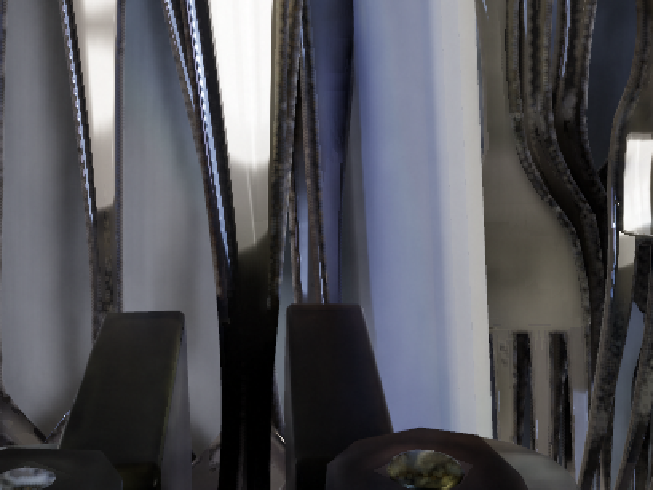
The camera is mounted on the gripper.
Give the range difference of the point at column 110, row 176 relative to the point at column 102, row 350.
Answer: about 91 millimeters
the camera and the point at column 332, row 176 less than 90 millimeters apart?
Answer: no
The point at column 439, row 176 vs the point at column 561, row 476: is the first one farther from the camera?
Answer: yes
